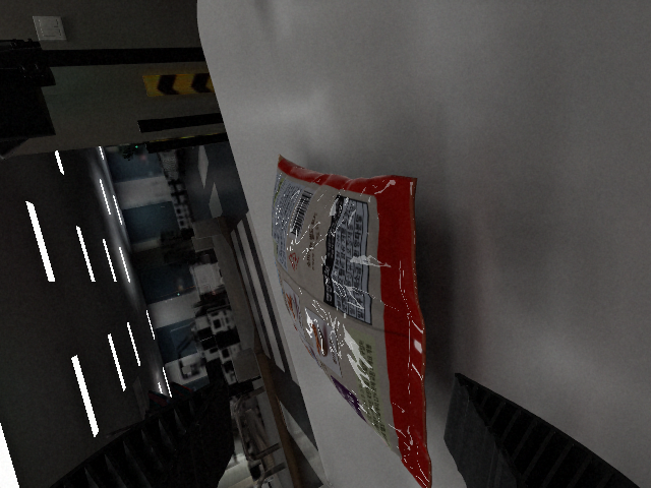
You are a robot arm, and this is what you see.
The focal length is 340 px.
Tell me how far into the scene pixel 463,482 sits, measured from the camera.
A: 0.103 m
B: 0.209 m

B

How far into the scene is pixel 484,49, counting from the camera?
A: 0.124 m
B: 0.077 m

A

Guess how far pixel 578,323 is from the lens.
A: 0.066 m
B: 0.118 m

B

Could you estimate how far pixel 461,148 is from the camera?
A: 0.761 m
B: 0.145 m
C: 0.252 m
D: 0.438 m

B

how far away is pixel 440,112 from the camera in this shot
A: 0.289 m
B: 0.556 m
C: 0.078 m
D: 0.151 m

D

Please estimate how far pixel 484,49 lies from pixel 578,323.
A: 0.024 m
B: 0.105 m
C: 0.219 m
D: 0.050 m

B

